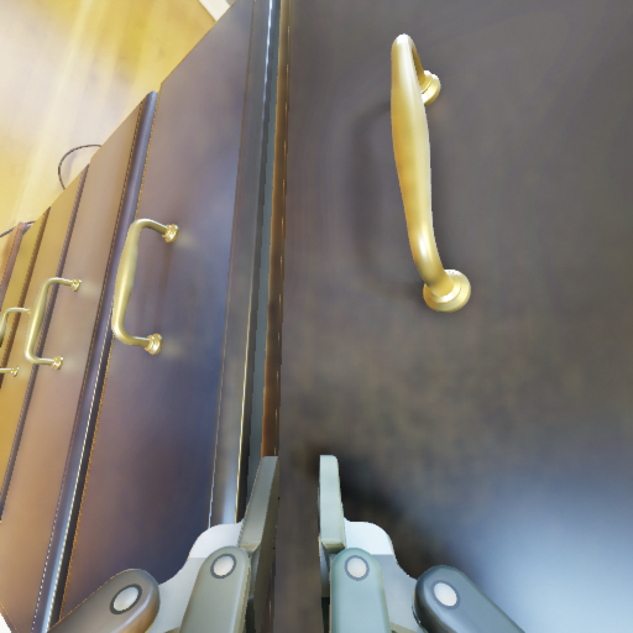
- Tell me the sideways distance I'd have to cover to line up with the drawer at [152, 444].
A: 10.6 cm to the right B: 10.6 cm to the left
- B
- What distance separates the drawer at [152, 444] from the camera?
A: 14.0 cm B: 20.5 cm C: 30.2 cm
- B
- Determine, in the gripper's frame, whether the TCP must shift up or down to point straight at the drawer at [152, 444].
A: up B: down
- B
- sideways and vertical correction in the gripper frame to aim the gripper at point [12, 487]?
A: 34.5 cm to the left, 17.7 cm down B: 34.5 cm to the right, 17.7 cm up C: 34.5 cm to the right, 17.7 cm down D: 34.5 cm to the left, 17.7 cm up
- A
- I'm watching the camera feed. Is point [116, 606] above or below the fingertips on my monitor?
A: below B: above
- A
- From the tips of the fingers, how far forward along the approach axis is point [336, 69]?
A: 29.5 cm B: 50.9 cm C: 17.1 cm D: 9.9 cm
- D
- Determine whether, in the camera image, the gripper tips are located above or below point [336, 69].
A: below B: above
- A
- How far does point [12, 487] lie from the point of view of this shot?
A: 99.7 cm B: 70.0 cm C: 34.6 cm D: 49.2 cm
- C
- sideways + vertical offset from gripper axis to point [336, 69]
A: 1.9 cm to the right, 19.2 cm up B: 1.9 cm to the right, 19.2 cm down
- A
